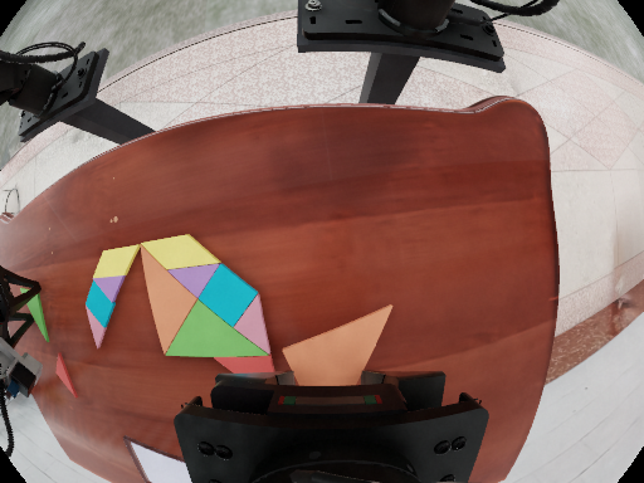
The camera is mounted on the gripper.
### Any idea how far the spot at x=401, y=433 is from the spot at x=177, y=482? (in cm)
39.9 cm

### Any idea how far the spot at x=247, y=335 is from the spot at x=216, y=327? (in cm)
2.7 cm

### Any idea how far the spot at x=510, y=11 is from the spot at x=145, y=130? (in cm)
59.6 cm

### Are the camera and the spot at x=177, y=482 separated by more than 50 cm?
no

